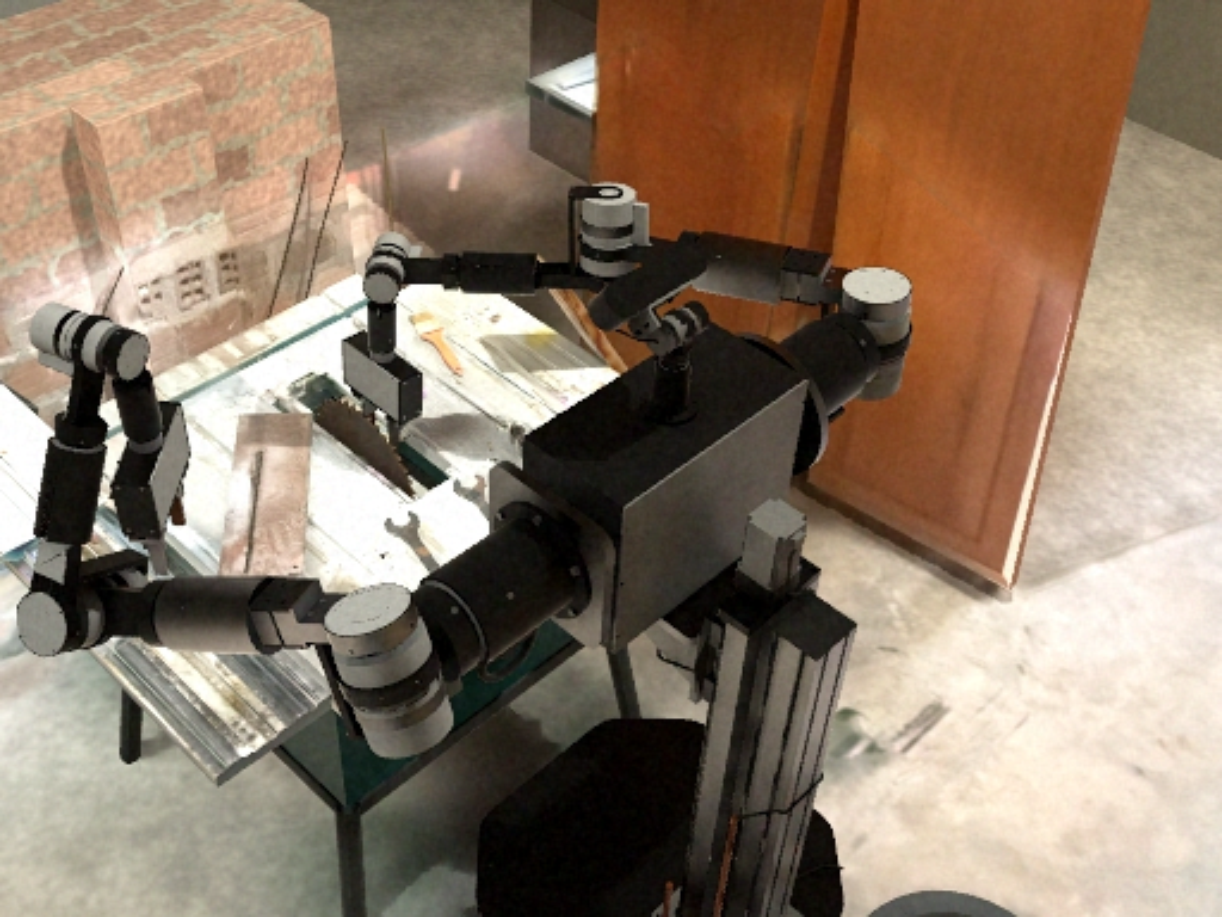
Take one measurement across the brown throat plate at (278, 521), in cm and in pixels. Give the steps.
Physical size ≈ 11.9 cm
Edge pixels: (229, 492), (307, 496)
Apparent size = √((307 − 229)² + (496 − 492)²) = 78 px
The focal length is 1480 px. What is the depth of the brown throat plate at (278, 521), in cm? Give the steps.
Depth = focal length × physical size / apparent size = 1480 × 11.9 / 78 = 225.8 cm
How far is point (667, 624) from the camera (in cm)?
184.1
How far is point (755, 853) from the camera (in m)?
2.03
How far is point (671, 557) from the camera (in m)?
1.78
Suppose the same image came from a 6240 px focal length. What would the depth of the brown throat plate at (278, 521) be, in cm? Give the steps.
Depth = focal length × physical size / apparent size = 6240 × 11.9 / 78 = 952.0 cm
